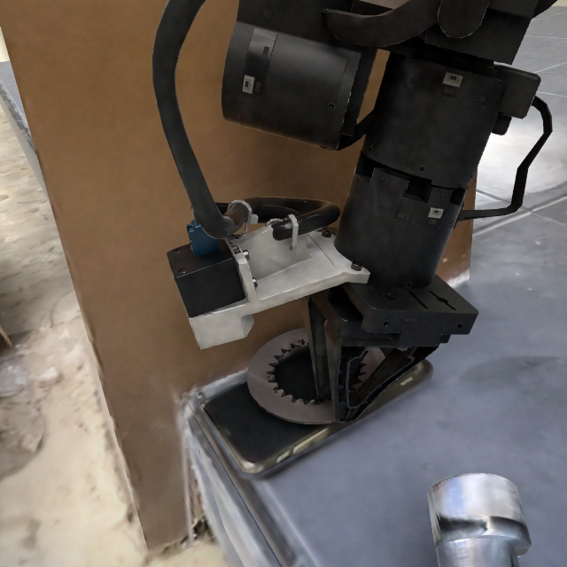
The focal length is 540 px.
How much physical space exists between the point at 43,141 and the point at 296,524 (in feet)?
0.810

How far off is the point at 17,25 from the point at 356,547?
310 millimetres

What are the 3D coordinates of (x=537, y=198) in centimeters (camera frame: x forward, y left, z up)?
(62.1, -29.3, 9.8)

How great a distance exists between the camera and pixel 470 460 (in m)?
0.321

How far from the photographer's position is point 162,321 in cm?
36.1

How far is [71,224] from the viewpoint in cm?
30.8

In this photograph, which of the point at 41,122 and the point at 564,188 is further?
the point at 564,188

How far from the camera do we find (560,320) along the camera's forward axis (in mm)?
426

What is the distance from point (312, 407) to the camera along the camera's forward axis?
1.119ft

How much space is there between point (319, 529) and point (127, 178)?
0.224 metres

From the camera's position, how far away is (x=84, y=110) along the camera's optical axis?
0.285 meters

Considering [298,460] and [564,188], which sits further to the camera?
[564,188]

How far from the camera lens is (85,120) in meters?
0.287

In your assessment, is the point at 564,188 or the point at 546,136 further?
the point at 564,188

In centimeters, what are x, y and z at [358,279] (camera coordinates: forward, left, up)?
(26.3, -3.7, 0.2)

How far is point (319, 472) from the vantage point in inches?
12.74

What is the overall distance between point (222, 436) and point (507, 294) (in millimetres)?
275

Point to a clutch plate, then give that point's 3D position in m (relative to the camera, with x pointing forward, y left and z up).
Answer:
(291, 412), at (0.339, -0.005, -0.081)
